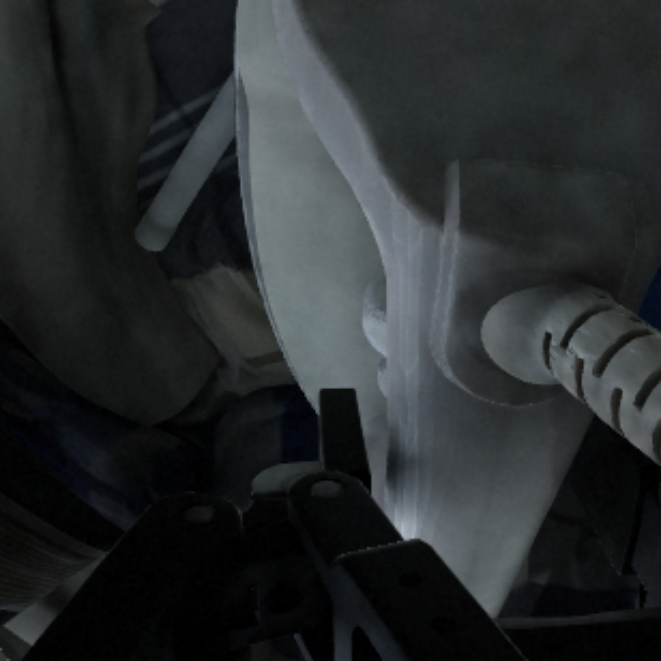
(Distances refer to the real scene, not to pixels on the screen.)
range the spot at pixel column 370, row 503 to the spot at pixel column 123, row 52: 366 millimetres
the spot at pixel column 456, row 398 range from camera: 122 millimetres
the spot at pixel column 370, row 503 camera depth: 117 millimetres
deeper object, the spot at pixel column 123, row 52 vs the spot at pixel column 453, row 451: the spot at pixel column 123, row 52
the spot at pixel column 61, row 529 depth estimate: 488 millimetres
the spot at pixel column 18, row 629 observed depth: 875 millimetres
the spot at pixel column 447, row 340 depth value: 113 millimetres
